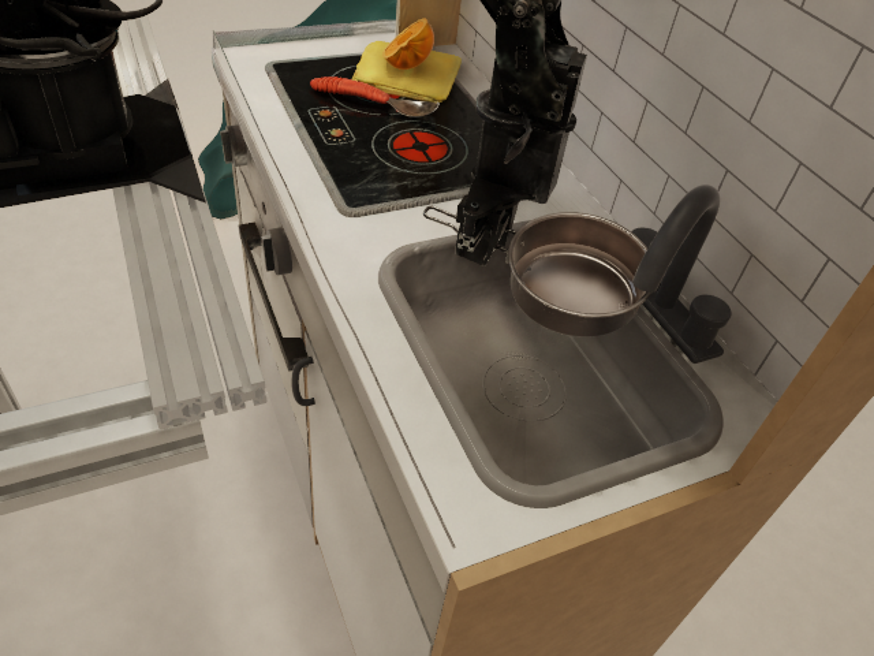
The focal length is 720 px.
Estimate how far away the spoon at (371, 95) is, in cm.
73.7
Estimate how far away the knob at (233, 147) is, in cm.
70.3
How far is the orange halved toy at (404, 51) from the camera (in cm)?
73.3
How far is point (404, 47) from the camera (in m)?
0.733
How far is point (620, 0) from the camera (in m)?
0.563
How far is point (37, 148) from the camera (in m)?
0.490
